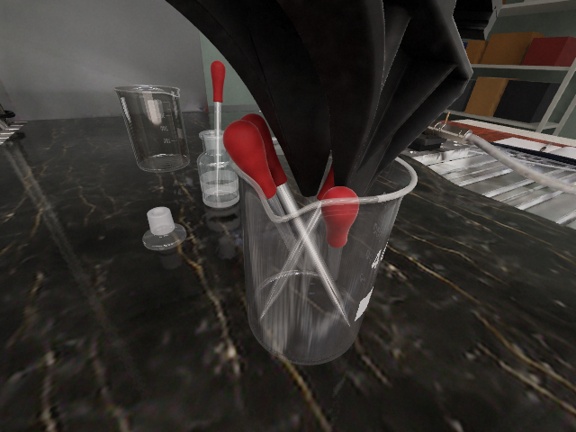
In camera coordinates, the red topped dropper at [219, 76] has a depth of 24.7 cm.
Out of the small clear glass stopper at [166, 236] and the empty clear glass beaker at [159, 103], closest to the camera is the small clear glass stopper.
The surface at [447, 42] has a depth from the camera of 6.8 cm.
